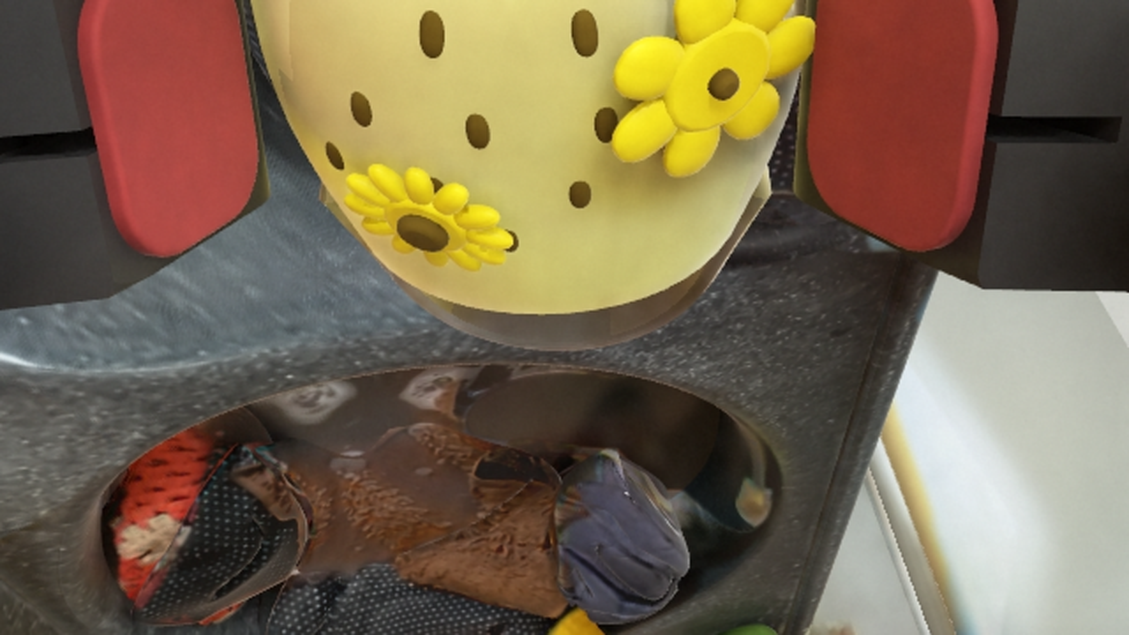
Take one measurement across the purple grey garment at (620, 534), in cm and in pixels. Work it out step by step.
True span ≈ 9.8 cm
Edge pixels: (557, 557), (675, 515)
Apparent span = √((675 - 557)² + (557 - 515)²) = 125 px
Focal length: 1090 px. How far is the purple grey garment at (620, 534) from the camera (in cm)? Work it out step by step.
Distance from the camera = focal length · true span / apparent span = 1090 · 9.8 / 125 = 85.5 cm
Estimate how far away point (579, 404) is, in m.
0.764
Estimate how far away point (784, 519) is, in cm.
79.4
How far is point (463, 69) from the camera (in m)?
0.133
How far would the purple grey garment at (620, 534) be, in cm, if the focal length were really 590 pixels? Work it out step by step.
Distance from the camera = focal length · true span / apparent span = 590 · 9.8 / 125 = 46.3 cm
